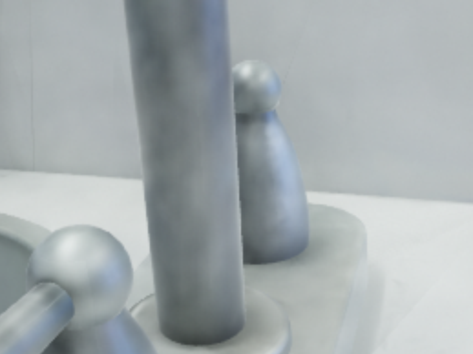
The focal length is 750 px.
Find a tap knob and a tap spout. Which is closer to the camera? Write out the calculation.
Tap knob: at (75, 342), depth ≈ 10.3 cm
Tap spout: at (181, 181), depth ≈ 14.1 cm
Comparison: 10.3 < 14.1
Closer to the camera: tap knob
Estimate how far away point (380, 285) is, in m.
0.215
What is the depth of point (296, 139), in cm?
27.5
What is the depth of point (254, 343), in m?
0.155
